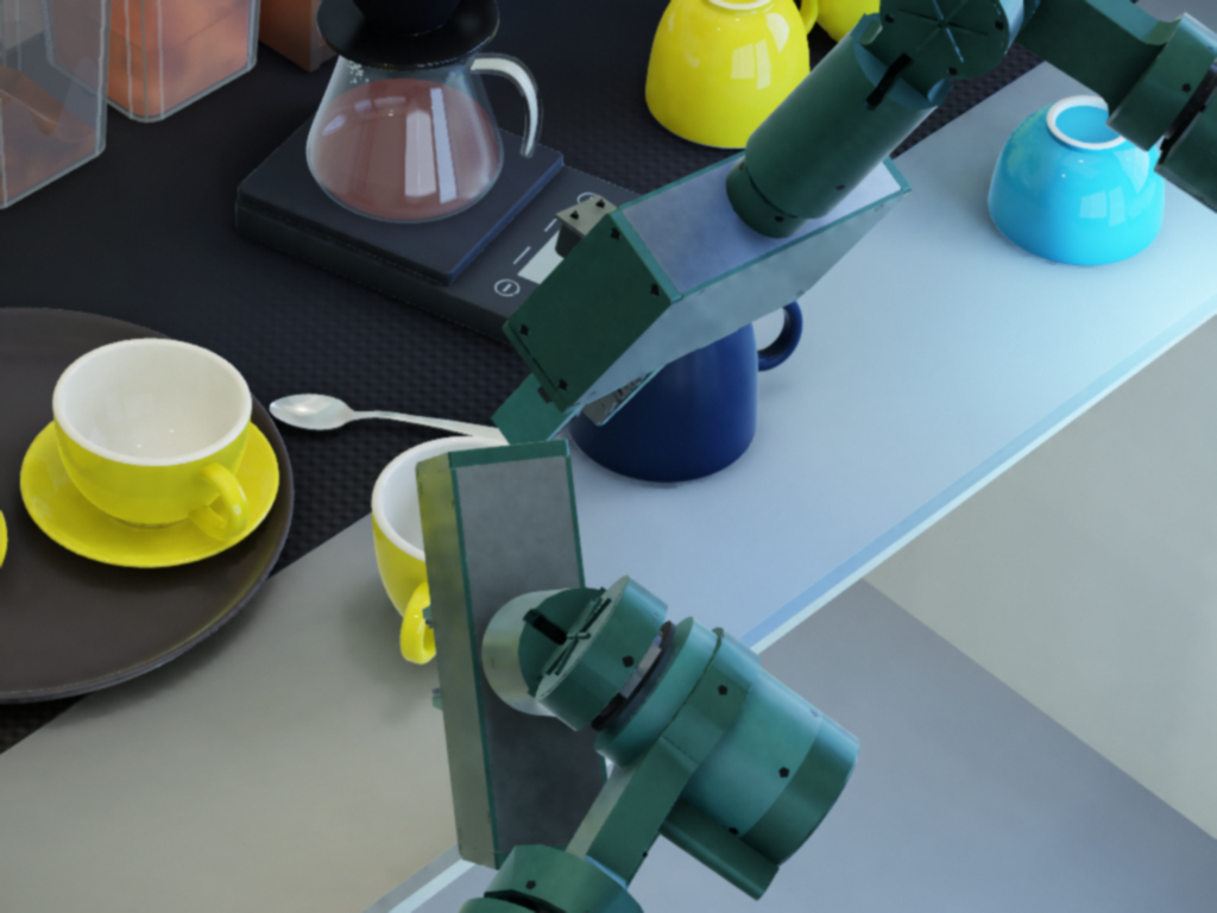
Looking through the camera, the yellow cup at pixel [128, 452] is about 2.02 m away.
The span of the yellow cup at pixel [128, 452] from edge to edge is 0.09 m.
From the glass coffee server at pixel [373, 113] to the yellow cup at pixel [128, 452] it is 0.23 m.
